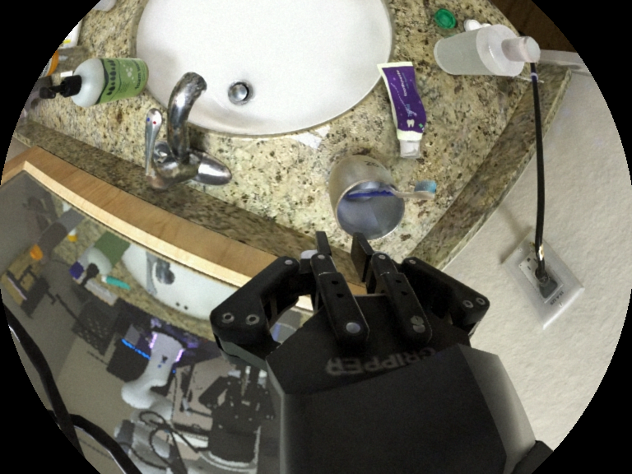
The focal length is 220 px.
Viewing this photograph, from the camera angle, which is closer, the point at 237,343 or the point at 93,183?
the point at 237,343

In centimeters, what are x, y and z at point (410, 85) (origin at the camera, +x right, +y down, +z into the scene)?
(12.2, -19.6, 22.2)

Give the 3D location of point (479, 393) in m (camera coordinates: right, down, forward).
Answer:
(0.032, 0.031, 0.027)

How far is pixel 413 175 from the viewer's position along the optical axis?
0.318m

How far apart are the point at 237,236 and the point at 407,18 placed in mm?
399

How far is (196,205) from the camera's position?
30.5 centimetres

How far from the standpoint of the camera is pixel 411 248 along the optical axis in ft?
1.326

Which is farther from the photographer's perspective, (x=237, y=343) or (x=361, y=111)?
(x=361, y=111)

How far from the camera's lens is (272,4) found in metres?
0.232

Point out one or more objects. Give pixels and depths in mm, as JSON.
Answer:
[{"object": "green soap pump bottle", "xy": [125, 79], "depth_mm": 162}, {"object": "black power cord", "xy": [537, 248], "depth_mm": 130}, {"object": "clear bottle", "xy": [472, 50], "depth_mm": 127}, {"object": "silver faucet", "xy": [177, 148], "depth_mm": 235}]

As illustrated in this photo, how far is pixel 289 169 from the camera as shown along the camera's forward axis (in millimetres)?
317

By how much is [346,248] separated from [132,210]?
0.361m

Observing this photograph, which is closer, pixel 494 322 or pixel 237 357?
pixel 237 357

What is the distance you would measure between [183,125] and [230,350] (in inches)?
10.02

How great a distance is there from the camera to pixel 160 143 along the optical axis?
26.9cm

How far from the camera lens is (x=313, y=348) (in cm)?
6.9

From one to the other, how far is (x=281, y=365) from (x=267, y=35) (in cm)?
48.3

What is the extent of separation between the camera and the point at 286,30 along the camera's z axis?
27.7 centimetres
